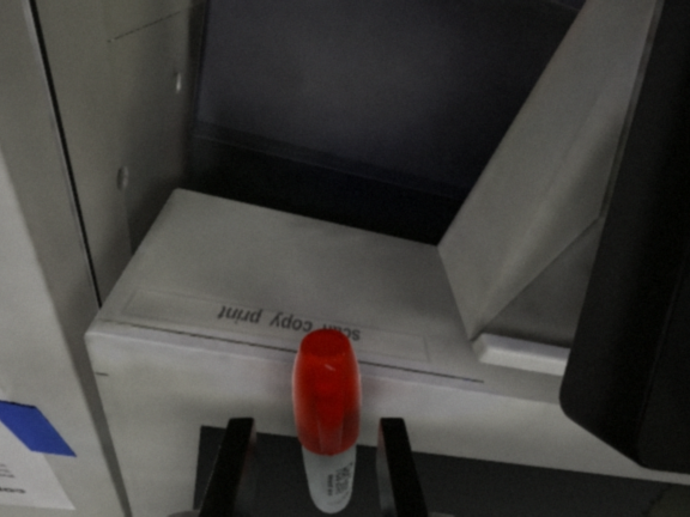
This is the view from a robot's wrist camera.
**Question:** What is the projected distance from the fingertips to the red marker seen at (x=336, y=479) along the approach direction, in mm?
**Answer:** Roughly 14mm ahead of the tips.

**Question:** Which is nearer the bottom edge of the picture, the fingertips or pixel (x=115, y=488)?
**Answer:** Pixel (x=115, y=488) is nearer the bottom of the picture than the fingertips.

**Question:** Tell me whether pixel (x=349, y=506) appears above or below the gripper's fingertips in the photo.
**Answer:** In the photo, pixel (x=349, y=506) is below the gripper's fingertips.

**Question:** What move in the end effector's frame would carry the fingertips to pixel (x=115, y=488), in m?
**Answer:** Shift 0.142m to the left, 0.149m down and 0.085m forward.

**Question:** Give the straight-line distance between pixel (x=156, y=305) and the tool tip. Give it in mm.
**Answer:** 69mm away.

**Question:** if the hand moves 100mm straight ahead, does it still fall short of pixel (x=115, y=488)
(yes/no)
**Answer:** no

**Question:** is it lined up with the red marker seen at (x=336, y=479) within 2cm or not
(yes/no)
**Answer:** no

